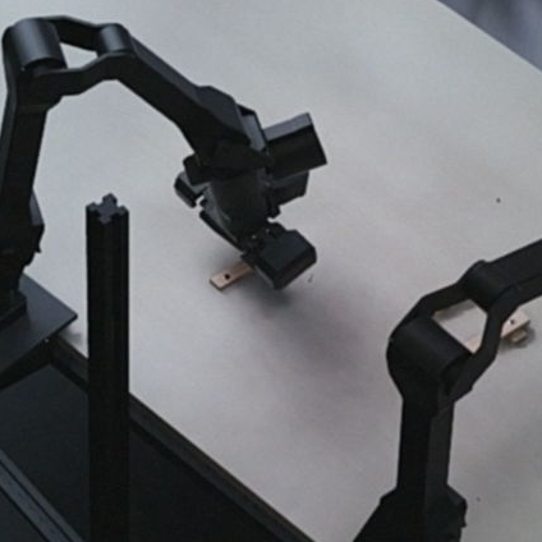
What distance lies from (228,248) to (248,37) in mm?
341

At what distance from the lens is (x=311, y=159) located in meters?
3.531

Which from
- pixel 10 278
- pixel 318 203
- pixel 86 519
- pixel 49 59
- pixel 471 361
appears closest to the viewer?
pixel 471 361

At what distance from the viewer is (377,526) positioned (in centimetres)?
324.6

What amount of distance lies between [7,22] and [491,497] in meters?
0.898

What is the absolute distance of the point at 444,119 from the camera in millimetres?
3870

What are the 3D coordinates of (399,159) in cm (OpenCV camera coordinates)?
(15.0, -13.0, 382.6)

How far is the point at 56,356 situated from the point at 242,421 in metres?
0.230

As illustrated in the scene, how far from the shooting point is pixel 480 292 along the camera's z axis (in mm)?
3029

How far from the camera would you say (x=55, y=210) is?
3756mm

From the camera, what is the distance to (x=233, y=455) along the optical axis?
352.9cm

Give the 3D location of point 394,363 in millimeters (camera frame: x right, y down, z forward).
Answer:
(114, 86, 3043)

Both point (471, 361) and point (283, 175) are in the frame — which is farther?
point (283, 175)

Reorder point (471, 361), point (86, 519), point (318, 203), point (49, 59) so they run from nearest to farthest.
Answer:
1. point (471, 361)
2. point (49, 59)
3. point (318, 203)
4. point (86, 519)

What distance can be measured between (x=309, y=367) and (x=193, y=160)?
0.274 metres

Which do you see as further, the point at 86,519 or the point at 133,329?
the point at 86,519

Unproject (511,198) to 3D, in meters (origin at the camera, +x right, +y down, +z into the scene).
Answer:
(0.278, -0.083, 3.790)

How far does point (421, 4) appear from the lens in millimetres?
3997

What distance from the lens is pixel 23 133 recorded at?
11.115 ft

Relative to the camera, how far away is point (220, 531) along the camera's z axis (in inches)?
173.02

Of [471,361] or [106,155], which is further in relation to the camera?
[106,155]

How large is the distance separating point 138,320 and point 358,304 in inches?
9.74

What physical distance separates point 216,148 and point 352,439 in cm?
35.4
